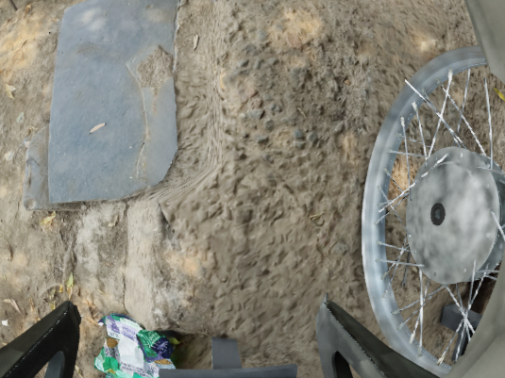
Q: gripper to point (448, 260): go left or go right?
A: right
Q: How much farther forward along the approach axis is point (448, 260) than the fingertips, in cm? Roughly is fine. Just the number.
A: 15
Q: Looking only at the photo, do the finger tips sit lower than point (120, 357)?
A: no
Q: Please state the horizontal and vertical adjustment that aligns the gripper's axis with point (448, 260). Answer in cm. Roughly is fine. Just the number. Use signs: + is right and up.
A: [+33, -13]
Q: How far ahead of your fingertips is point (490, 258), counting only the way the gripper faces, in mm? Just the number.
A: 113
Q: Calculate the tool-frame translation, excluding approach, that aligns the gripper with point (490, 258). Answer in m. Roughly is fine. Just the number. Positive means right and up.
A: [+0.38, -0.11]
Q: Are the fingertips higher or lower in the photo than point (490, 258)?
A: lower
